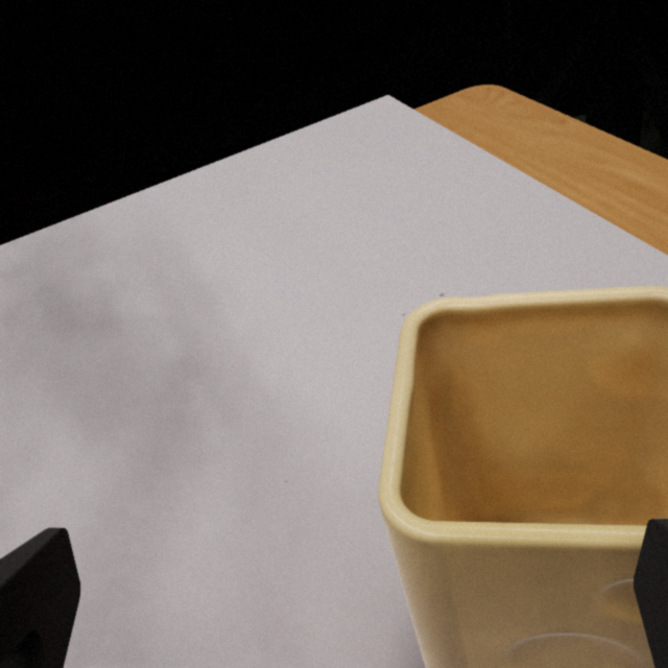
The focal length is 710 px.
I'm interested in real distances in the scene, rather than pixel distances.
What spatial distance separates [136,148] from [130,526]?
1.283 metres

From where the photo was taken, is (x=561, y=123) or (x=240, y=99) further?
(x=240, y=99)

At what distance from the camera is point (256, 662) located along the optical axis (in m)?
0.250

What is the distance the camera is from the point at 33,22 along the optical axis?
127.7cm

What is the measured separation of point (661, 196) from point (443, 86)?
127.7 centimetres

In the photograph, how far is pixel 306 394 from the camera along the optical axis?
1.140 feet

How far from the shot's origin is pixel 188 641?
0.856 feet

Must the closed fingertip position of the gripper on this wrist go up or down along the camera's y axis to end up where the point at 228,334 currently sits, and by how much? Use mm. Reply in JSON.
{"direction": "up", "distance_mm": 34}

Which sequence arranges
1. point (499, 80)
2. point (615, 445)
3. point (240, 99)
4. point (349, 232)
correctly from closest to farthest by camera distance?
point (615, 445), point (349, 232), point (240, 99), point (499, 80)

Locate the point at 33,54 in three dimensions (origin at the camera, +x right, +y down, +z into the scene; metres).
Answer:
(-0.546, -0.508, 1.297)

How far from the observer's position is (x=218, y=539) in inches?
11.52

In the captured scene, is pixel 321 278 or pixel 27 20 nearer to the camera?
pixel 321 278

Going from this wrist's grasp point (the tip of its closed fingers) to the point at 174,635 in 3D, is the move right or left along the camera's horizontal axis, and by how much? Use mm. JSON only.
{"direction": "left", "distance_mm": 62}

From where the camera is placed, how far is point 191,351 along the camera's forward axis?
1.284 ft

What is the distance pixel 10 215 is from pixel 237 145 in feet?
1.584

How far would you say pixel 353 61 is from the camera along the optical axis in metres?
1.512

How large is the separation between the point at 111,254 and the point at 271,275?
13.2cm

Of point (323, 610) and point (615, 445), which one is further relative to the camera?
point (323, 610)

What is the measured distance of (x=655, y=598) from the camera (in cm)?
10.3

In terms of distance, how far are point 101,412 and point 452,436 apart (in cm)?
20.5

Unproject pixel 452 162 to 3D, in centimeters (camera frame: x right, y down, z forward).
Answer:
(8.2, -11.9, 49.4)

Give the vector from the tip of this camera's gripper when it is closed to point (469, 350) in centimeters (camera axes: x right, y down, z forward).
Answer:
(3.8, -2.9, 10.3)

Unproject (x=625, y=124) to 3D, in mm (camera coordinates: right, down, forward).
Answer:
(601, -431, 1471)

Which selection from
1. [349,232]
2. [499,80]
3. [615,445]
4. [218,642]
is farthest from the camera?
[499,80]

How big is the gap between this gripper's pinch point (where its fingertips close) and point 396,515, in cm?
4.4

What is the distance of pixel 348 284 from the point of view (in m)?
0.409
